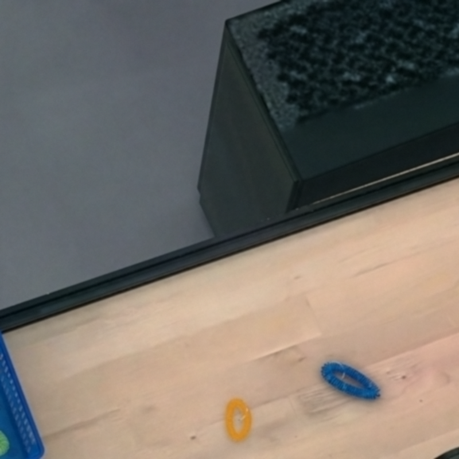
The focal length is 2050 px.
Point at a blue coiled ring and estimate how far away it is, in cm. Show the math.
Location: (329, 374)
Edges: (322, 366), (378, 396)
Span in the image = √((378 − 322)² + (396 − 366)²) = 64 px
True span ≈ 6.6 cm
Distance = focal length × true span / span in the image = 2050 × 6.6 / 64 = 211.4 cm
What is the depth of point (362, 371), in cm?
209.2
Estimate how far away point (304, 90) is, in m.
2.512
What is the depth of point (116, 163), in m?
3.048
